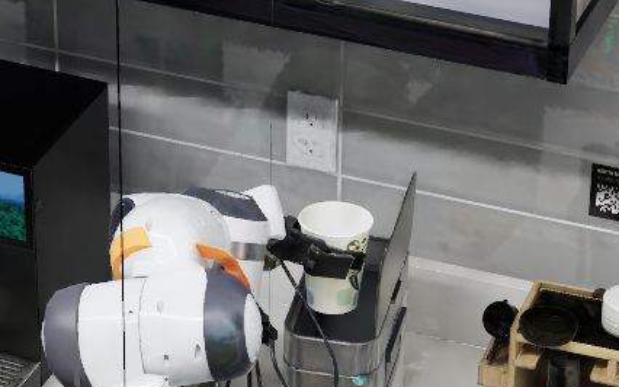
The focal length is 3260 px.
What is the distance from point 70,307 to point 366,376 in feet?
2.466

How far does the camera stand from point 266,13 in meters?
3.729

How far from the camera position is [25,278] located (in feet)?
13.391

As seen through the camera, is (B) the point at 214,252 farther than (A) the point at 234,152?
No

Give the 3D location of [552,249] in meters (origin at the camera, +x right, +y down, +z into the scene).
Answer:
(0.311, 0.071, 4.162)

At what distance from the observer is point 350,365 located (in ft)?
12.782

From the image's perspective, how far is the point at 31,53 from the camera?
430.3 centimetres

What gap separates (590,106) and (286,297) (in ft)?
1.755

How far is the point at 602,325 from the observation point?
395.1cm

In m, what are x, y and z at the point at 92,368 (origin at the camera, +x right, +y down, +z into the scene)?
(-0.214, 0.173, 3.222)

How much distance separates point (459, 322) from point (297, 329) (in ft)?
1.097

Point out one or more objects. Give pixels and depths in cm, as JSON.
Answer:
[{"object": "black round lid", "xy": [555, 328], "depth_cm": 393.9}]

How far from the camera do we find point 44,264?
408.9 cm

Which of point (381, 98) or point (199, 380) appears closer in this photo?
point (199, 380)

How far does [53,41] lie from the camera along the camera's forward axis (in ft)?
14.046

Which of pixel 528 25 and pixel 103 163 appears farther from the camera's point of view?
pixel 103 163

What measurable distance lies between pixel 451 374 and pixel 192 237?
98.1 cm

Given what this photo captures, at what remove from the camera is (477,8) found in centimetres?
368.2
